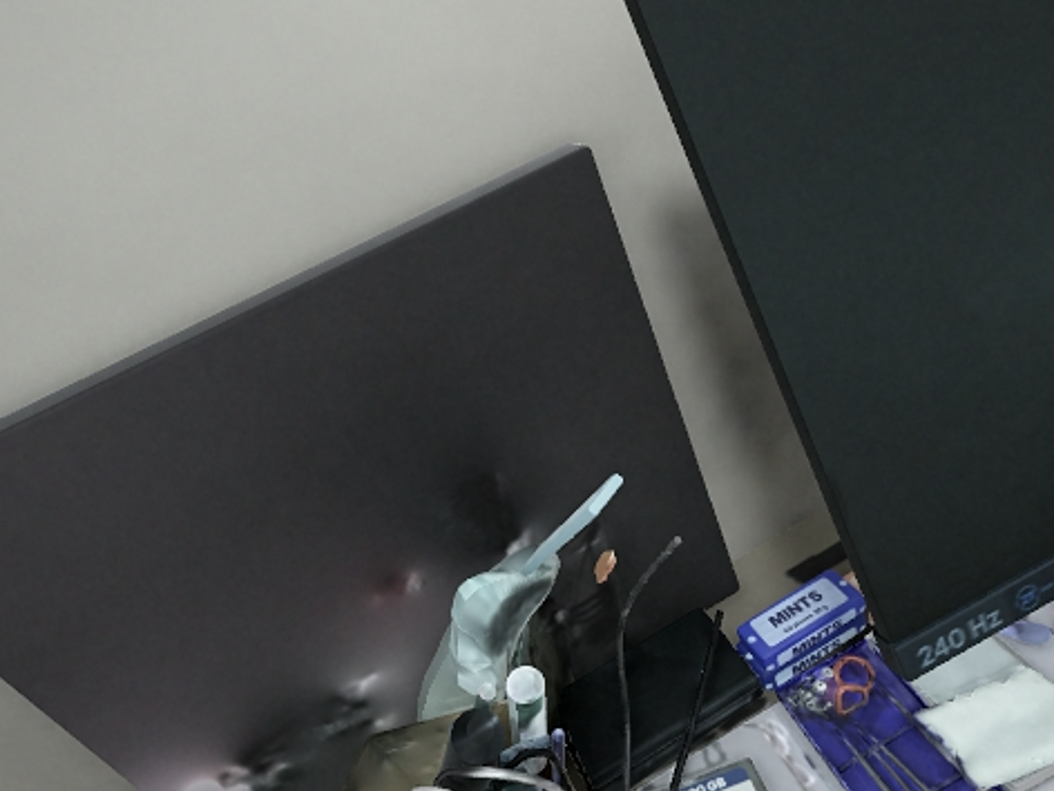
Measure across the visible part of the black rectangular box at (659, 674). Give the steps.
Real size ≈ 10.7 cm
Edges: (637, 764), (673, 621)
Apparent size = √((673 - 637)² + (764 - 621)²) = 147 px
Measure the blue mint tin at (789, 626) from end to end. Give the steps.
Real size ≈ 8.8 cm
Edges: (750, 652), (852, 586)
Apparent size = √((852 - 750)² + (652 - 586)²) = 121 px
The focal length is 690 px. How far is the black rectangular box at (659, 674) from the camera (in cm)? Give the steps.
Depth = focal length × real size / apparent size = 690 × 10.7 / 147 = 50.2 cm
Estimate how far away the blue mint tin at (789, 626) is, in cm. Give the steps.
Depth = focal length × real size / apparent size = 690 × 8.8 / 121 = 50.2 cm
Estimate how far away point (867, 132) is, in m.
0.29
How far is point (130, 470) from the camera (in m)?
0.37
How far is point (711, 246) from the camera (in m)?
0.48
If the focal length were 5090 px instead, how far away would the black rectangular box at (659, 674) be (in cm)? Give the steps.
Depth = focal length × real size / apparent size = 5090 × 10.7 / 147 = 370.5 cm
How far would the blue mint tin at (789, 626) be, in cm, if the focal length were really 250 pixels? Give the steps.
Depth = focal length × real size / apparent size = 250 × 8.8 / 121 = 18.2 cm
